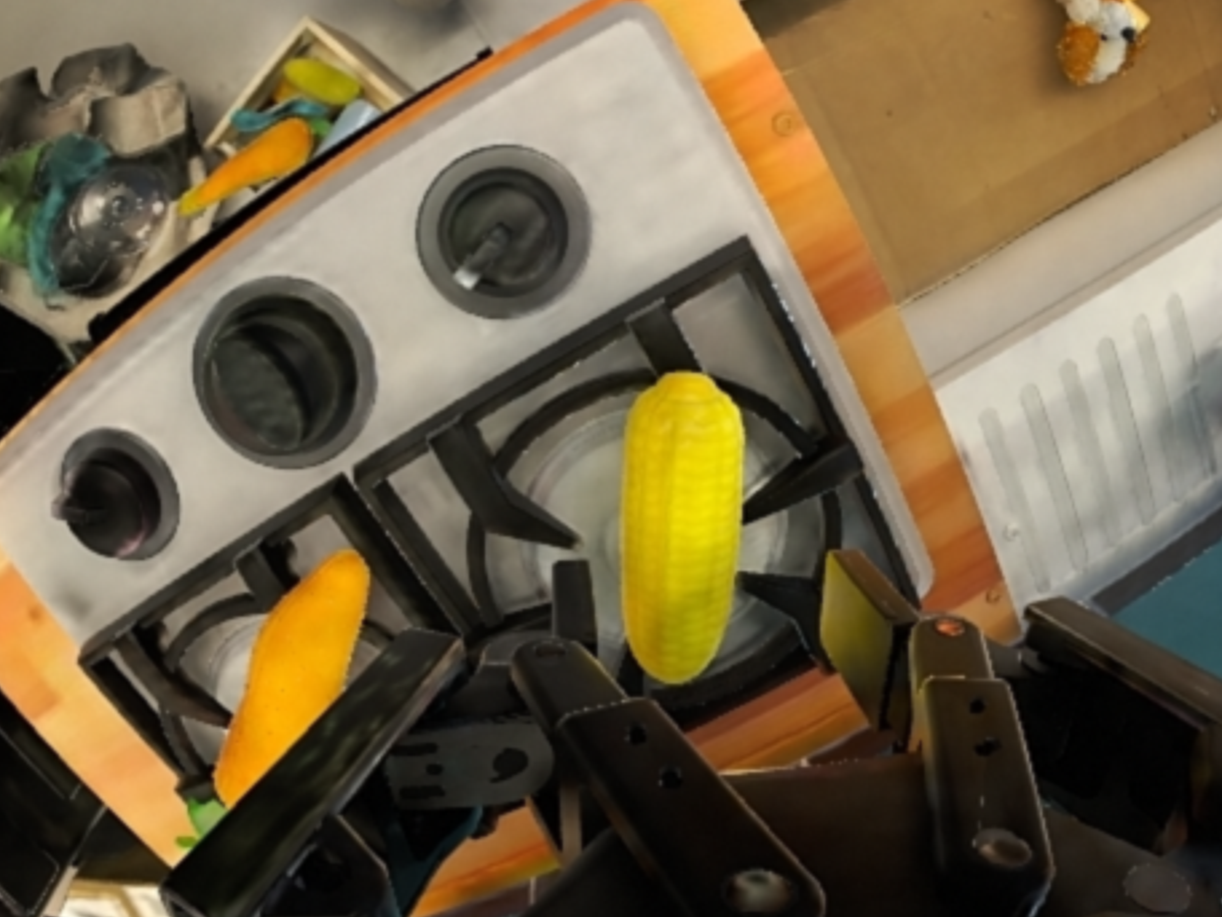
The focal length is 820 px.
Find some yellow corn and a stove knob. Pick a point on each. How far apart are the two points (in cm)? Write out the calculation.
Yellow corn: at (665, 620), depth ≈ 21.5 cm
Stove knob: at (261, 365), depth ≈ 21.1 cm
Difference across the image ≈ 13.0 cm
Depth difference = 21.5 - 21.1 = 0.4 cm
Straight-line distance = sqrt(difference across the image^2 + depth difference^2) = sqrt(13.0^2 + 0.4^2) = 13.0 cm
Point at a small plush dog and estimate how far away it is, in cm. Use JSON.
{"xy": [1097, 4], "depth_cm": 26.5}
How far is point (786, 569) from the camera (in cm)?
26.6
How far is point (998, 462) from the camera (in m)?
0.27
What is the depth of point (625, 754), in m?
0.09
